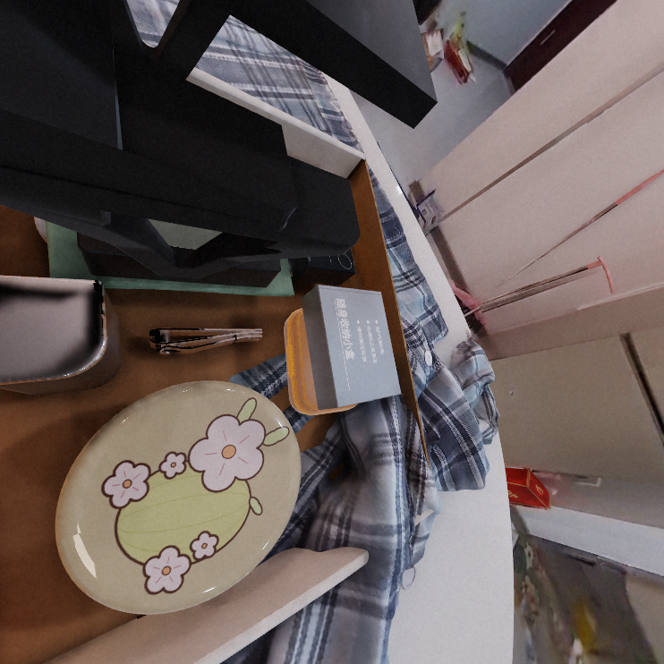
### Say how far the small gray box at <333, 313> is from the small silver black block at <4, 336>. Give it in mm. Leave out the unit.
112

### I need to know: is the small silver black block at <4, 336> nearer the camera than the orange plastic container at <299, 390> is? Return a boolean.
True

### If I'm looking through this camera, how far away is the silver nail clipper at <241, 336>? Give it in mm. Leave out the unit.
157

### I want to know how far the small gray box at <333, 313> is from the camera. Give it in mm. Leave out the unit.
149

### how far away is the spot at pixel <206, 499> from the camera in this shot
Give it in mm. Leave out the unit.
96

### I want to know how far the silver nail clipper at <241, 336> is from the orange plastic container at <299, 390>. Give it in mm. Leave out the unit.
43

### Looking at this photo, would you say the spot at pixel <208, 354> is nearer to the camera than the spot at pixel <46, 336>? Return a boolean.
False

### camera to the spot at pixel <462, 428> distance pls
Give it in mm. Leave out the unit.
189

